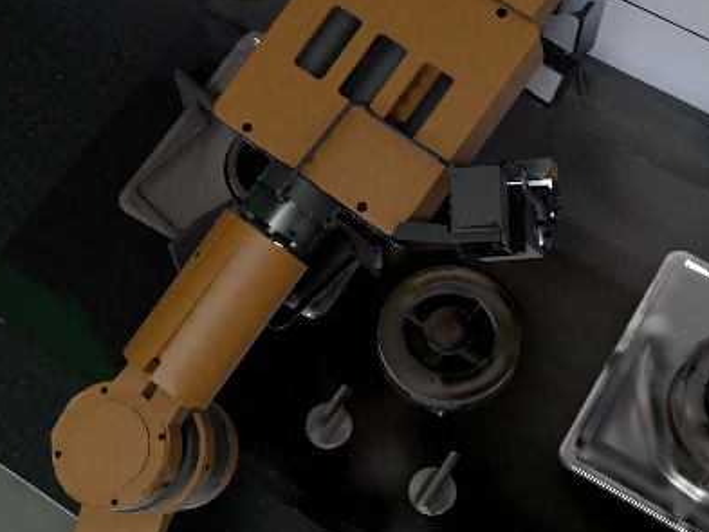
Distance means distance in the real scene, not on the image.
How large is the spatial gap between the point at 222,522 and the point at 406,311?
0.684ft

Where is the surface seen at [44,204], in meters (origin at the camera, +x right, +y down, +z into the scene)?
(-0.257, -0.051, 0.972)

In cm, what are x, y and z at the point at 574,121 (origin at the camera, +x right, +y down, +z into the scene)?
(18.8, -12.4, 100.2)

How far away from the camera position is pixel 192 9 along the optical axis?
1.059 meters

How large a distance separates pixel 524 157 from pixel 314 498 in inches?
13.04

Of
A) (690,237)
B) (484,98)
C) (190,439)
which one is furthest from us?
(690,237)

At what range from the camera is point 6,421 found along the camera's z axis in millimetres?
909

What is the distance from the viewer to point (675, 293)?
92.4cm

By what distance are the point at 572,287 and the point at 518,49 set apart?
40.3 cm

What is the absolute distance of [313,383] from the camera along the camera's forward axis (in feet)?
2.967

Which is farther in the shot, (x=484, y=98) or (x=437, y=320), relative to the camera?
(x=437, y=320)

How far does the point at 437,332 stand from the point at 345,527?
15.8 cm

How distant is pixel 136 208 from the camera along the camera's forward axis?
961 mm

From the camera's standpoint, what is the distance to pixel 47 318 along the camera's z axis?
3.057 feet

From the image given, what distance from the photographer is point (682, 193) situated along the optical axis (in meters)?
0.961

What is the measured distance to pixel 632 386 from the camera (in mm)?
895

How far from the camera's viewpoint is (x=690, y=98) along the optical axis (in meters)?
0.999

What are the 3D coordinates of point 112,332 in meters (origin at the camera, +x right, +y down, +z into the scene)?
(-0.190, 0.052, 0.925)

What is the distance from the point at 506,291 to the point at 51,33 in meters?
0.471

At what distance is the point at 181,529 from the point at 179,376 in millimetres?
345

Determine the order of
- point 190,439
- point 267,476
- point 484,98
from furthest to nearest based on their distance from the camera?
point 267,476
point 190,439
point 484,98

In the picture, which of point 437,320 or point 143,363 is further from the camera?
point 437,320

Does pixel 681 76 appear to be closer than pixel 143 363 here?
No
